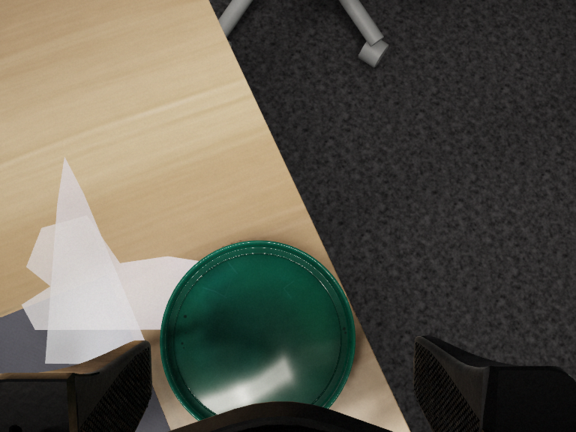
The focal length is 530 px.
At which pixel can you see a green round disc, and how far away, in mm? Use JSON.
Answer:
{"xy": [269, 329], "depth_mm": 243}

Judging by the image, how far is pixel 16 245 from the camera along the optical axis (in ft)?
0.809

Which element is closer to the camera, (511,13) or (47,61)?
(47,61)

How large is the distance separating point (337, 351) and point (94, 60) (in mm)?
190

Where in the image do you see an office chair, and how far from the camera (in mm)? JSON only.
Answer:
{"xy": [370, 28], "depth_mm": 1031}

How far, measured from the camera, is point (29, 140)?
10.22 inches

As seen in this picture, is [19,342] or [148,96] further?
[148,96]

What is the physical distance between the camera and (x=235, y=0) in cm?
100.6

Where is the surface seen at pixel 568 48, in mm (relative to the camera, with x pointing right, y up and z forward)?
(613, 366, 1159)

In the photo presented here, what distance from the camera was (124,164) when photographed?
10.27 inches

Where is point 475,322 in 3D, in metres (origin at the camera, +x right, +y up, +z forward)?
(0.351, -0.198, 0.990)

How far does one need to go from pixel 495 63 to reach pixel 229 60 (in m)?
1.005

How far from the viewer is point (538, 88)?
3.698 ft

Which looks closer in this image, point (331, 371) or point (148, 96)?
point (331, 371)

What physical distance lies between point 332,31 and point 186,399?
100.7cm

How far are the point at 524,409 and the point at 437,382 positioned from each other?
4.3 cm

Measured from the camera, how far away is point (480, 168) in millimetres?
1069

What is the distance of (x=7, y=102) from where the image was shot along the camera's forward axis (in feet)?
0.863

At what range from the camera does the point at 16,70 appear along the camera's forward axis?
0.879ft
